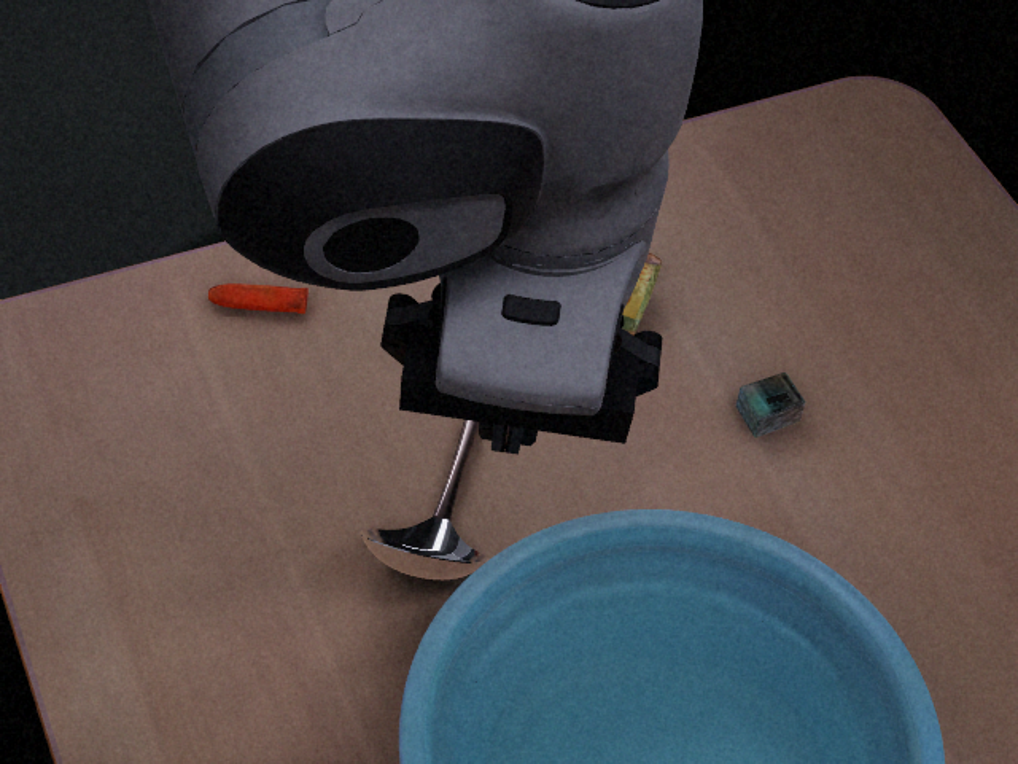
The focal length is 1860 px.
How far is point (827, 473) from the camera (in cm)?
109.7
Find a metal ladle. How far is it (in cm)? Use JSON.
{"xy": [431, 553], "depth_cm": 104.0}
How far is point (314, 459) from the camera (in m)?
1.083
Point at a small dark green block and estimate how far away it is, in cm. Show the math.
Pixel: (775, 409)
Edges: (740, 415), (800, 393)
Size in pixels = √((800 - 740)² + (415 - 393)²) = 64 px
True size ≈ 3.8 cm
Distance = focal length × true size / size in pixels = 1860 × 3.8 / 64 = 110.4 cm
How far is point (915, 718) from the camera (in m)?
0.892
